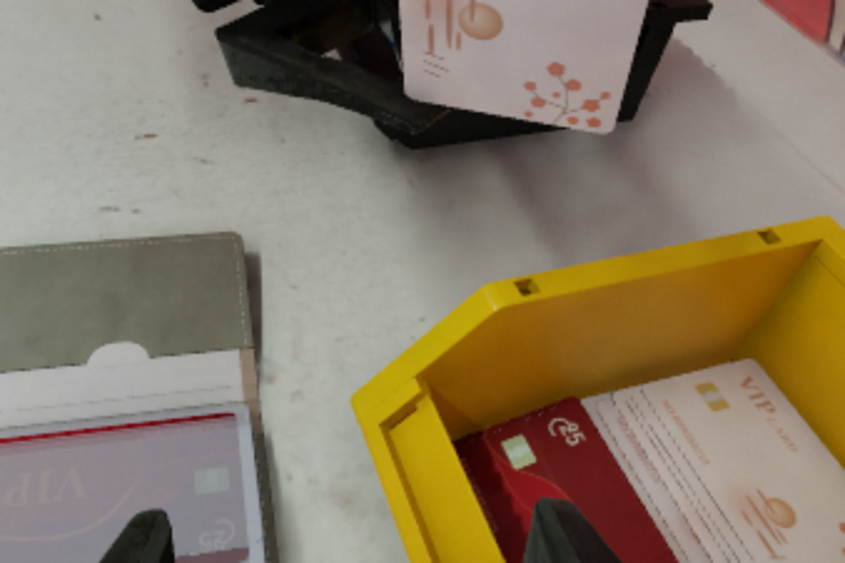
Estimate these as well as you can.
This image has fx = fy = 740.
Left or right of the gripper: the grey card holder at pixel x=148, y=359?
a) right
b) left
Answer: b
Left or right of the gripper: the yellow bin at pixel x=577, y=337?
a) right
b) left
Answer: a
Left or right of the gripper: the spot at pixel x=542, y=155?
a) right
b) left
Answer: a
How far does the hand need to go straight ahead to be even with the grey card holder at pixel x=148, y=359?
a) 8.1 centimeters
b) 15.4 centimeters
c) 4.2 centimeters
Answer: b
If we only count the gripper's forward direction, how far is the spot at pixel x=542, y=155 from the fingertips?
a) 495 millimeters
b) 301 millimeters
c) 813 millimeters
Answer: b
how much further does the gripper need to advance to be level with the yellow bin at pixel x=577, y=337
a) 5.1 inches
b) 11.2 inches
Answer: a
